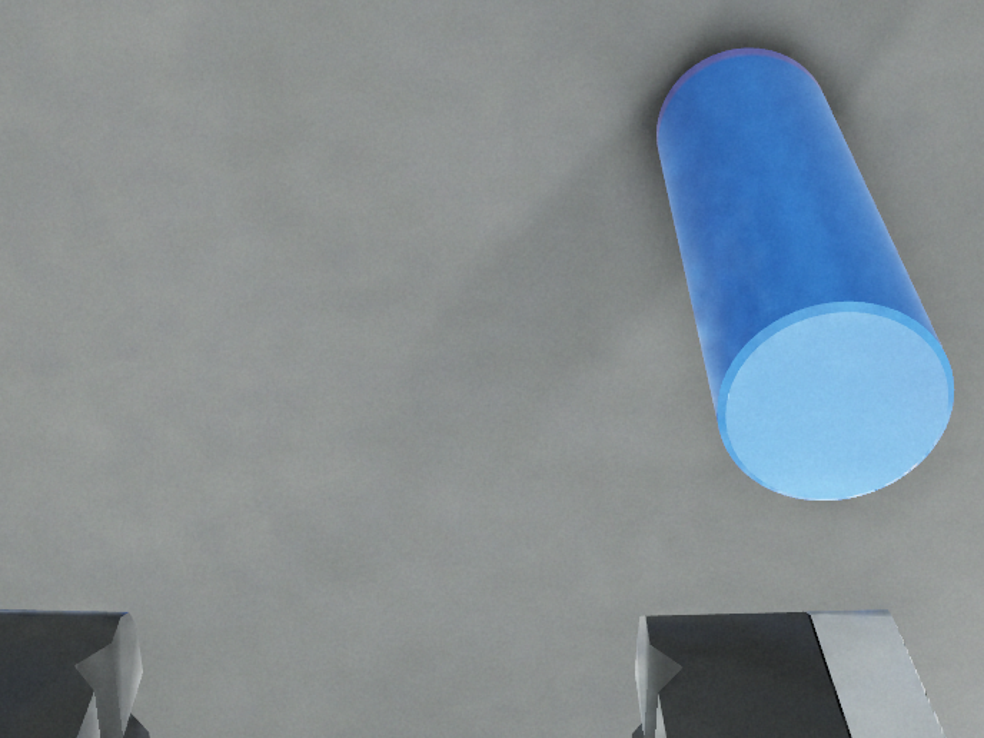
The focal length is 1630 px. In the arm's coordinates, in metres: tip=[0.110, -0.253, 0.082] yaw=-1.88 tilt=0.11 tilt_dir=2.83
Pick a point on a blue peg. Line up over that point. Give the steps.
Blue peg: pixel (864, 351)
Spot straight below the gripper: (421, 220)
Offset right in the picture ≈ 0.032 m
Offset up in the picture ≈ 0.015 m (as if seen from straight overhead; perspective puts the point's pixel below the landing spot)
Picture right, in the arm's axes = (cos(yaw), sin(yaw)) = (cos(-1.88), sin(-1.88)) = (-0.304, -0.953)
Picture up, in the arm's axes = (-sin(yaw), cos(yaw)) = (0.953, -0.304)
Move = offset right × picture right + offset up × picture up = 0.032 × (-0.304, -0.953) + 0.015 × (0.953, -0.304) = (0.005, -0.035) m
New position = tip + move = (0.110, -0.253) + (0.005, -0.035) = (0.115, -0.288) m
Length of the move = √(0.005² + (-0.035)²) = 0.035 m
Already lined up (within 0.02 m)? 0.035 ≥ 0.02, so no
